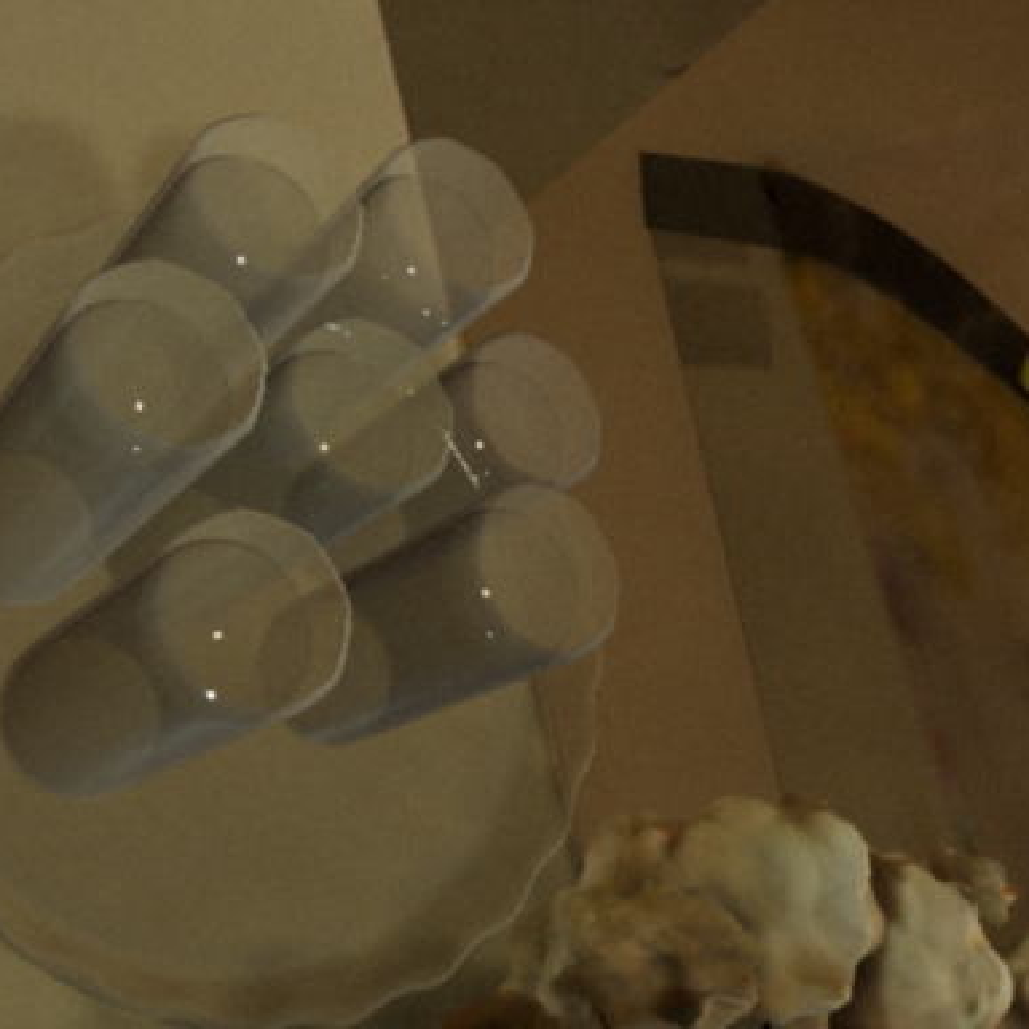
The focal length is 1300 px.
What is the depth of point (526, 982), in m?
0.447
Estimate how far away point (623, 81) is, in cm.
174.8
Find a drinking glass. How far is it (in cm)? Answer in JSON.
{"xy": [491, 593], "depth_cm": 40.8}
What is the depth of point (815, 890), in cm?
30.6
